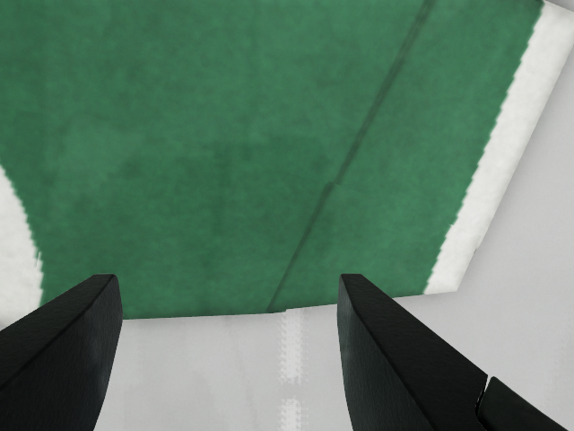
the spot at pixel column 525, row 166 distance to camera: 18 cm
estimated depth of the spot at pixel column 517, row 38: 15 cm
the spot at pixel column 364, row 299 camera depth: 8 cm
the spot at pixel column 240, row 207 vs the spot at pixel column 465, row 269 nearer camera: the spot at pixel column 240, row 207
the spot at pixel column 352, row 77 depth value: 14 cm
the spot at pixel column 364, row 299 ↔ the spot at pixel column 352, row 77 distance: 8 cm
